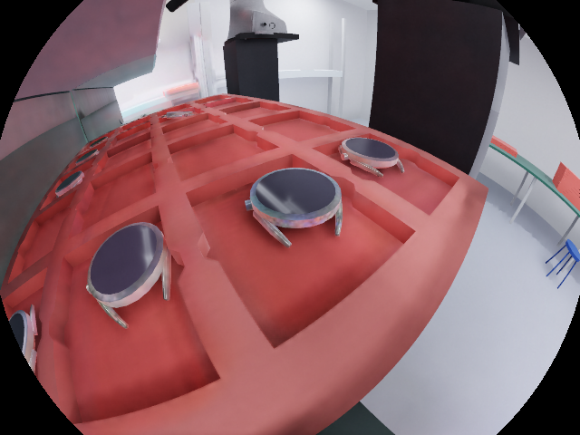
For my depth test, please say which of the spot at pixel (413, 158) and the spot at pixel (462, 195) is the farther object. the spot at pixel (413, 158)
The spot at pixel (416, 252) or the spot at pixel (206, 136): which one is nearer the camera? the spot at pixel (416, 252)
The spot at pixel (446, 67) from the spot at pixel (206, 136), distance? about 9.9 inches
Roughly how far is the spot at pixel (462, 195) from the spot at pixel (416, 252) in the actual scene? about 2.9 inches
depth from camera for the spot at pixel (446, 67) about 4.6 inches
